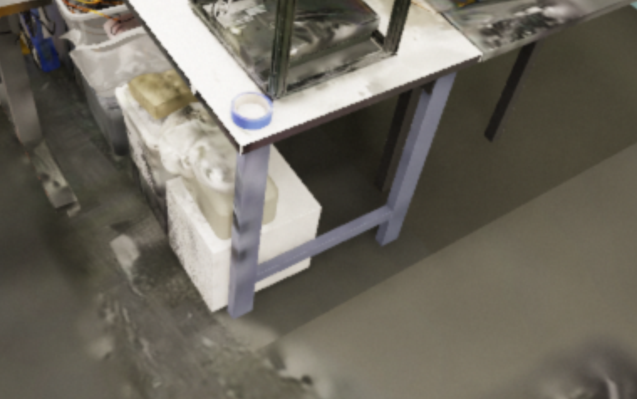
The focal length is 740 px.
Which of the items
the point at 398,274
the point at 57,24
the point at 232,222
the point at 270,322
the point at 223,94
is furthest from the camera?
the point at 57,24

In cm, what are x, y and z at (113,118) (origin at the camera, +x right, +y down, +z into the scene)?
(-71.5, -28.2, 259.2)

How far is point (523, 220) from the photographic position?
2.830 metres

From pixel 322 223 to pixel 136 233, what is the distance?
66.0 centimetres

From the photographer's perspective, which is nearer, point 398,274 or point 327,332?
point 327,332

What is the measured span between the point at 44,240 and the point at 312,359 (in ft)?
3.254

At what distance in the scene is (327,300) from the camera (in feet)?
8.168

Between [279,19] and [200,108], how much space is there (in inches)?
24.43

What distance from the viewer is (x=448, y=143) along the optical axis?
3.043 meters

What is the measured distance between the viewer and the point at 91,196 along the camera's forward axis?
2639 mm

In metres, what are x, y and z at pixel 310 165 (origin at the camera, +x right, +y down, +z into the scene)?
(-0.029, -0.133, 2.870)

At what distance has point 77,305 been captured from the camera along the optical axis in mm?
2359

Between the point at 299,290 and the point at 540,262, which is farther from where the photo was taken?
the point at 540,262

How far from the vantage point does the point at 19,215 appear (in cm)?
255.0

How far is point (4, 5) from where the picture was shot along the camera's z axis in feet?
5.182

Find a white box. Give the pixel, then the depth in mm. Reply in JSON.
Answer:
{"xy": [190, 230], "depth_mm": 2264}

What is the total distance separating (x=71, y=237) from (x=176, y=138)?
0.731 metres

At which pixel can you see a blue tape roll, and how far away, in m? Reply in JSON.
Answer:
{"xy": [253, 96], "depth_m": 1.765}

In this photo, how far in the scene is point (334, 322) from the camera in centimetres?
243.9
